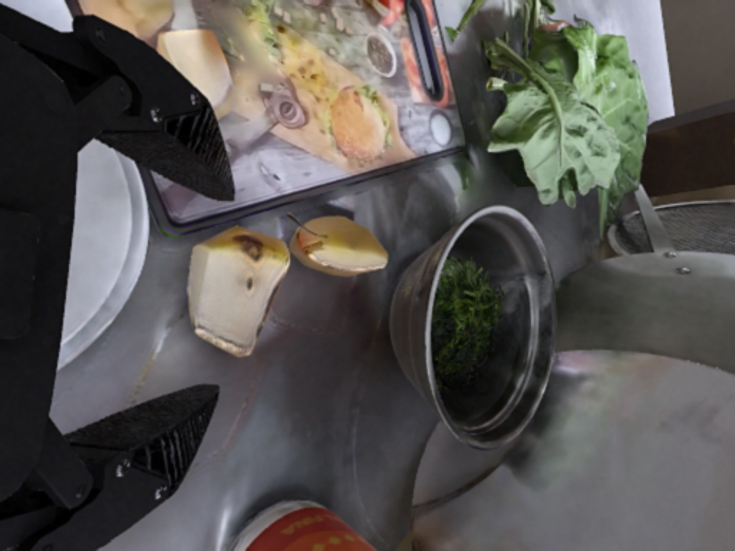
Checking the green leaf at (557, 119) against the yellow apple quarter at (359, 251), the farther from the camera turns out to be the green leaf.
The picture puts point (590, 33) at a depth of 39 cm.
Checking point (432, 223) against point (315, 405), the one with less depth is point (315, 405).
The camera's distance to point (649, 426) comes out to 31 cm.
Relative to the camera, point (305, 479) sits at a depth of 26 cm.
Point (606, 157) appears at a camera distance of 34 cm.
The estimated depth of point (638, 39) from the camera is 83 cm.
